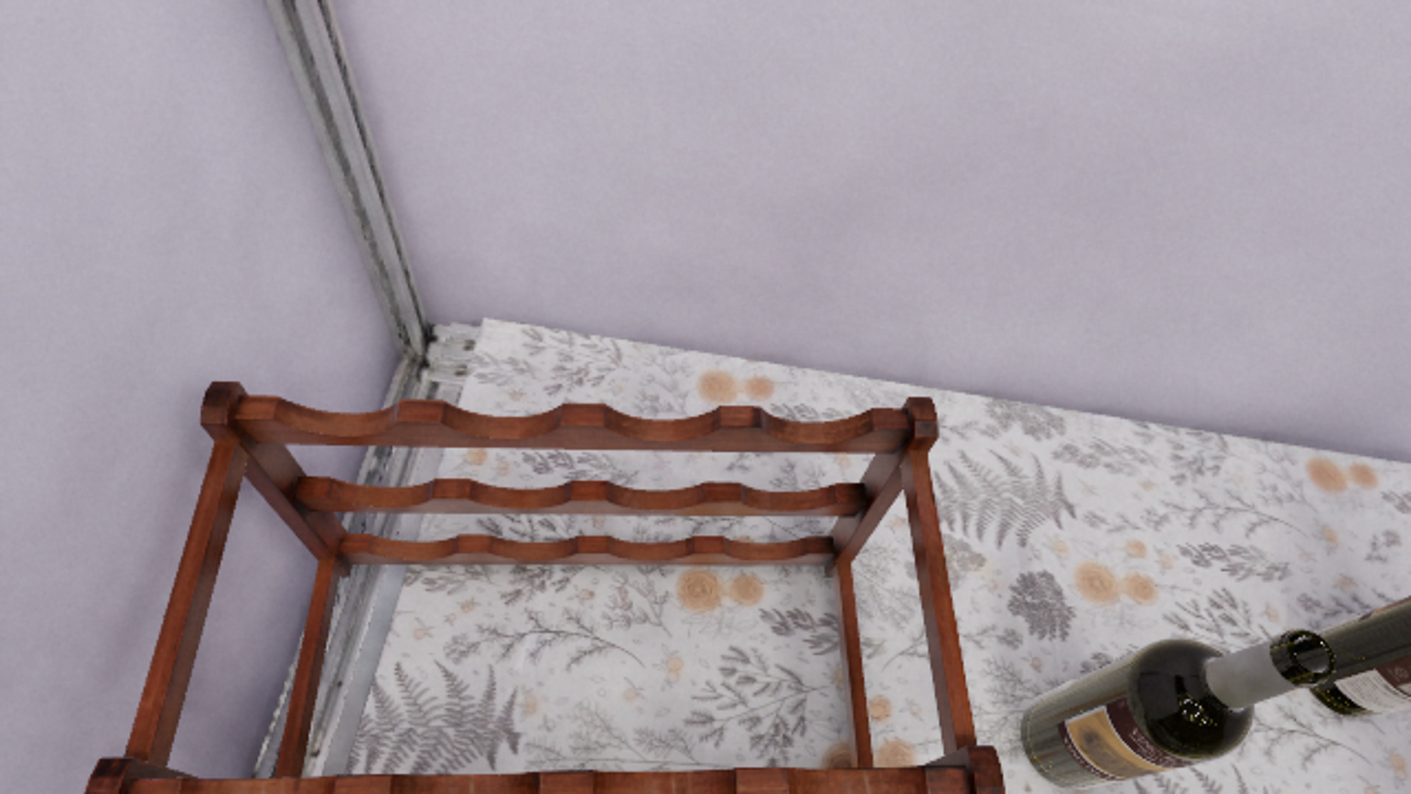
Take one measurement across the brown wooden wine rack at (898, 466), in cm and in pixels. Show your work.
Real size ≈ 43.1 cm
Opposite edges: (171, 587), (950, 587)
Size in the image = 950 − 171 = 779 px
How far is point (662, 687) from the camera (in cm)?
70.1
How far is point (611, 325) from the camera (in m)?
0.867
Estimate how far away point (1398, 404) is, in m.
0.843
